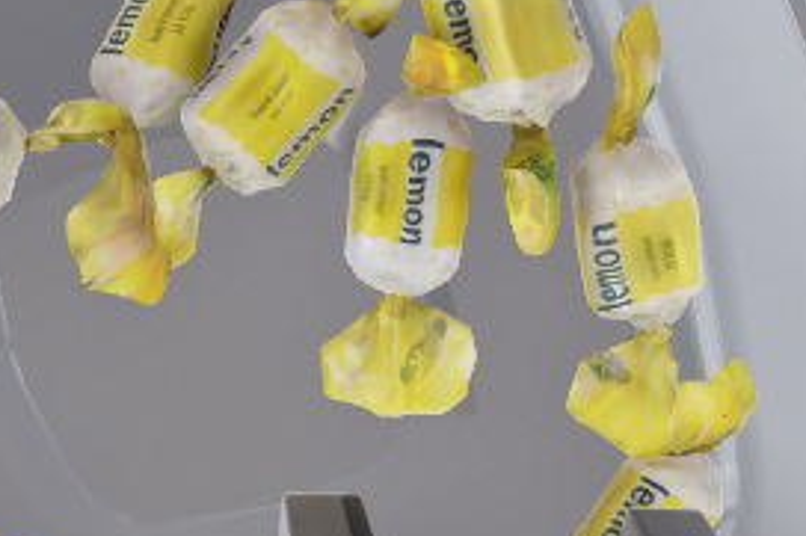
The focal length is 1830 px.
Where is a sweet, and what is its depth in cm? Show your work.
Position in the image: (422, 202)
Opposite edges: (388, 414), (450, 44)
Size in pixels = √((450 − 388)² + (414 − 44)²) = 375 px
Real size ≈ 4.8 cm
Depth = focal length × real size ÷ size in pixels = 1830 × 4.8 ÷ 375 = 23.4 cm
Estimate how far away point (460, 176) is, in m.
0.232
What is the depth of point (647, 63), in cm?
22.6
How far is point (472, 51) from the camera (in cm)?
22.6
